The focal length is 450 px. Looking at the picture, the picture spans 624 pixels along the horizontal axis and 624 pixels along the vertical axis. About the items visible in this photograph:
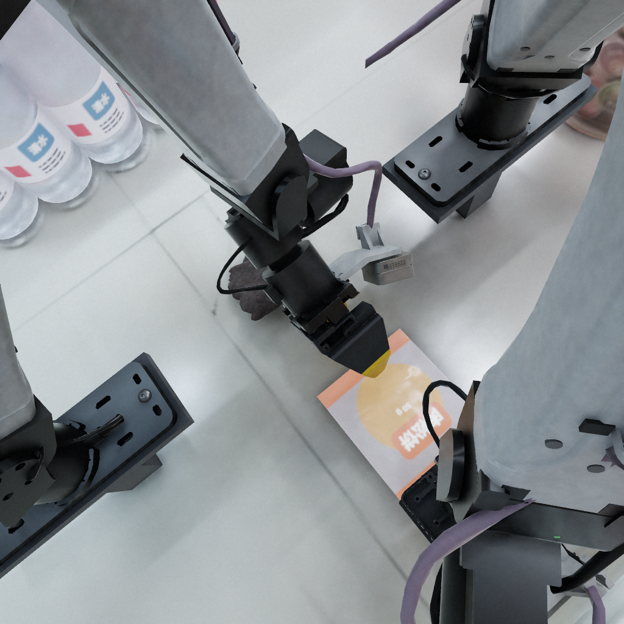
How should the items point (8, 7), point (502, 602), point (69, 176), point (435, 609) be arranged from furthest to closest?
1. point (69, 176)
2. point (435, 609)
3. point (502, 602)
4. point (8, 7)

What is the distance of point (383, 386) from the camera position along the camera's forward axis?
1.530 ft

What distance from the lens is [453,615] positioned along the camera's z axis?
254mm

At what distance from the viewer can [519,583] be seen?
0.234 metres

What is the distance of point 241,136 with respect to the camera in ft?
0.890

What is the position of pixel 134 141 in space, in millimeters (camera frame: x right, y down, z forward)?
(-250, -240, 636)

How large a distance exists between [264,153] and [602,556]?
0.293 m

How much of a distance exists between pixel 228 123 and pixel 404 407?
1.039ft

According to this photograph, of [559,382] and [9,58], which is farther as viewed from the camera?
[9,58]

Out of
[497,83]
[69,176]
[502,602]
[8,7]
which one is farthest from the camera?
[69,176]

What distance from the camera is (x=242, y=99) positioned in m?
0.256

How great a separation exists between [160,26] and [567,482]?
0.799 feet

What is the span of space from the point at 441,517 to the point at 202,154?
322 mm

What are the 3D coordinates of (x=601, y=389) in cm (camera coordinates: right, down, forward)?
(8.1, 2.2, 12.6)

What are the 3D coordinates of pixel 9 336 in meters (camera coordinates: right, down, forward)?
(-0.157, 0.013, 0.233)

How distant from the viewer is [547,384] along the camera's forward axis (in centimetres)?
14.5

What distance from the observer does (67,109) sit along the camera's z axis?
0.544 meters

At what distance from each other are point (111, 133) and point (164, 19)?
0.470m

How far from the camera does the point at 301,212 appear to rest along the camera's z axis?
368 millimetres

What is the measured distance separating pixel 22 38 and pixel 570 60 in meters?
0.502

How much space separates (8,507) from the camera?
0.289 m

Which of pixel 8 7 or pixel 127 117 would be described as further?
pixel 127 117

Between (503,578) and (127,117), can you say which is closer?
(503,578)
